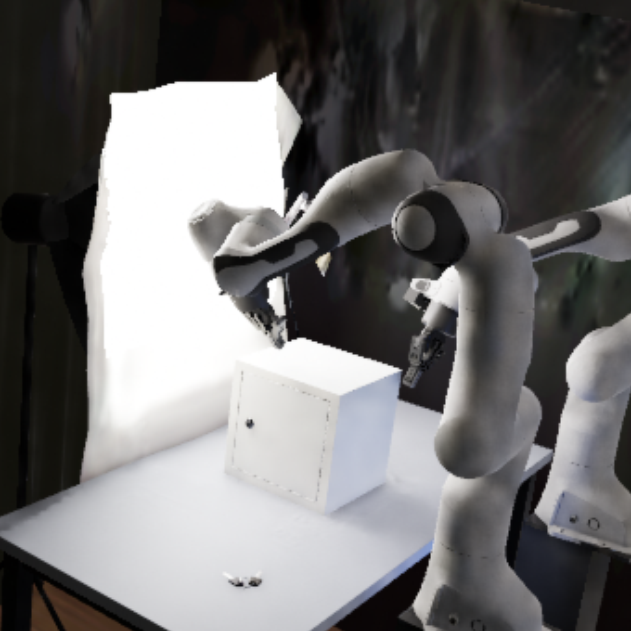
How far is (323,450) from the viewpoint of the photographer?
2016 mm

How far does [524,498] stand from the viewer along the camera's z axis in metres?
2.506

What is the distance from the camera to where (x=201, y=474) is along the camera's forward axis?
84.74 inches

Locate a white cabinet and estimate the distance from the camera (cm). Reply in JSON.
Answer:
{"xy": [316, 403], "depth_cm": 200.8}

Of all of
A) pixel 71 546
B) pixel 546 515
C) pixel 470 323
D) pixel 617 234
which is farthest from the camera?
pixel 546 515

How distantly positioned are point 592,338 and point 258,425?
65.2 cm

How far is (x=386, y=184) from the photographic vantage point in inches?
64.94

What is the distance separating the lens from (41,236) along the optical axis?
239.8 centimetres

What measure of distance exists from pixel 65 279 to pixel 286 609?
99.8cm

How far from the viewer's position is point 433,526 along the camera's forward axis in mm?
2068

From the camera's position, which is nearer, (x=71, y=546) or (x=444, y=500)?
(x=444, y=500)

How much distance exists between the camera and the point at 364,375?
2.096 meters

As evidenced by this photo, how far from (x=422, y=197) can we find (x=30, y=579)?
3.217 feet

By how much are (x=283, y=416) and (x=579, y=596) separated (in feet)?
2.205

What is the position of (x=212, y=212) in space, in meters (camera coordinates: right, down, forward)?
(-0.183, -0.183, 1.868)

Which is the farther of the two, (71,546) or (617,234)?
(617,234)

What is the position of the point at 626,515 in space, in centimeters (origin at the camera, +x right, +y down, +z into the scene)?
(58.4, 37.6, 206.8)

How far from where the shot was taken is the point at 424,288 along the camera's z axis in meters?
2.147
